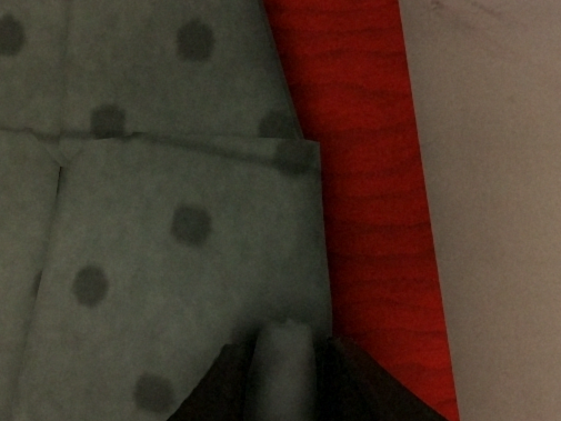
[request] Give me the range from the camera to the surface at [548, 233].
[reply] I'd say 165 millimeters.
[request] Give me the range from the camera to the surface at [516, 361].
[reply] I'd say 166 millimeters.
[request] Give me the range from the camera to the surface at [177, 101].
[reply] I'd say 85 millimeters.
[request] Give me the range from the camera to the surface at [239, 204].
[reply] I'd say 82 millimeters.
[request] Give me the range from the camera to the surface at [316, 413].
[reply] I'd say 71 millimeters.
